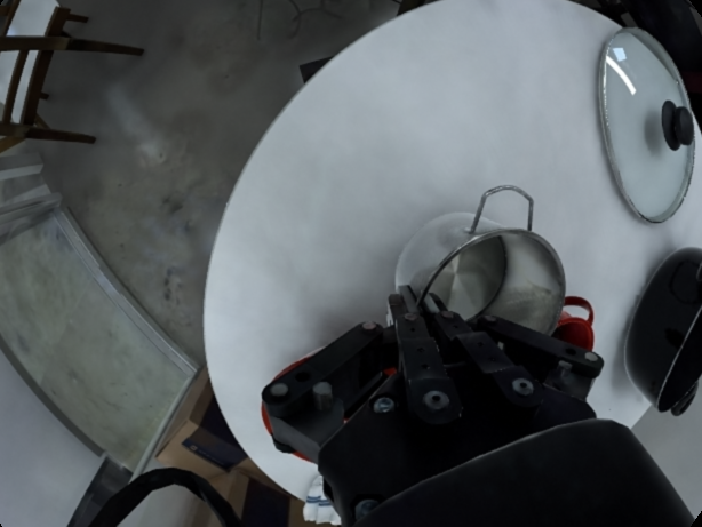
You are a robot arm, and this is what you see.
Between the black pot @ 669,326 and the chair @ 88,45, the greater distance from the camera belongs to the chair.
The 3D distance between the chair @ 88,45 and the point at 289,422 comes to 114 cm.
The glass pot lid @ 649,140 lies at roughly 18 cm from the camera.
